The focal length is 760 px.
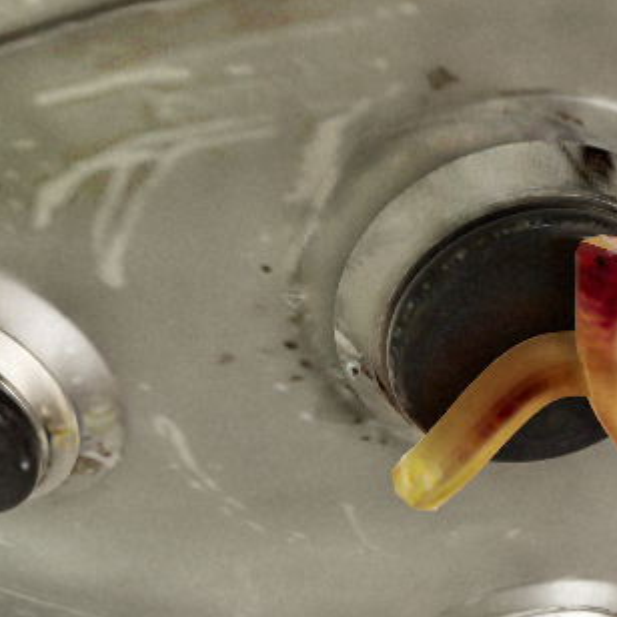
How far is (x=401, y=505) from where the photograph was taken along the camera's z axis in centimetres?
30.0

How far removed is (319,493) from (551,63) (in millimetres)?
185

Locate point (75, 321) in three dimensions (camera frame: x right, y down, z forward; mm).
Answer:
(-79, 5, 250)

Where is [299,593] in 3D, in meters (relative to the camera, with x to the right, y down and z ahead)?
(-0.005, 0.134, 0.339)

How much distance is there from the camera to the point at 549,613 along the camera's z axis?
0.331m

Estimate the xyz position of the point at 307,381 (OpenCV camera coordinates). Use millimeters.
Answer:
(0, 25, 262)

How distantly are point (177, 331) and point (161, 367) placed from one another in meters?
0.018

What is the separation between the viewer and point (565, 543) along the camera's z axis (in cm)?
31.5

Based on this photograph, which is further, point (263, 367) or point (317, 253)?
point (263, 367)

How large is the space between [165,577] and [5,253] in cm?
17.8

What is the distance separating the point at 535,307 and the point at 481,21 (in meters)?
0.080

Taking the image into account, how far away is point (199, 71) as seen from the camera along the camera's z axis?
0.652ft

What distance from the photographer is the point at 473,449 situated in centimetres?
20.5

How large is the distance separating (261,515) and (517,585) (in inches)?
5.09

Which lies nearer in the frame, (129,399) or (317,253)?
(317,253)

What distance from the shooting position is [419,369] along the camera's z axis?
21.8cm

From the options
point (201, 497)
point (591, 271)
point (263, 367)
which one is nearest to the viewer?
point (591, 271)

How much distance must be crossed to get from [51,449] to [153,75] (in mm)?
141

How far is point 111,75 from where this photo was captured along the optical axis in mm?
200

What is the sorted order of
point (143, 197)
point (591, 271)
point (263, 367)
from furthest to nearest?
point (263, 367) → point (143, 197) → point (591, 271)

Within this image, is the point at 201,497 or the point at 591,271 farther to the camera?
the point at 201,497

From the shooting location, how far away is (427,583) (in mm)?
333

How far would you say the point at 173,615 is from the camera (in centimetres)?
35.6
